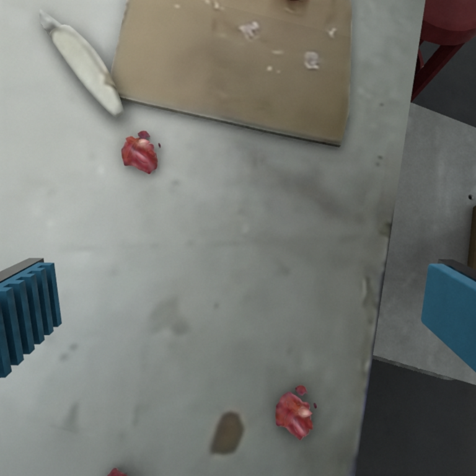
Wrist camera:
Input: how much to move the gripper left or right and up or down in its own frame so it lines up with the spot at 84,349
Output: left by 7.8 centimeters / down by 6.2 centimeters
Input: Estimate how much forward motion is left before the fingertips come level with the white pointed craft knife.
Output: 13.2 centimeters
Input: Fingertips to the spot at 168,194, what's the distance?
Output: 12.6 centimeters
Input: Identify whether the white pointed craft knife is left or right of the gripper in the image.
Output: left
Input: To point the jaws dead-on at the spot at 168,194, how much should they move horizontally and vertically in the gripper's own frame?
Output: left by 4.1 centimeters / up by 1.1 centimeters
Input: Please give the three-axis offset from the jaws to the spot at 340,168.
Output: right by 6.5 centimeters / up by 2.4 centimeters / forward by 14.8 centimeters
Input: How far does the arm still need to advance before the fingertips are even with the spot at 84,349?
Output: 7.5 centimeters
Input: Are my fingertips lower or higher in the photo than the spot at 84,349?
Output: higher
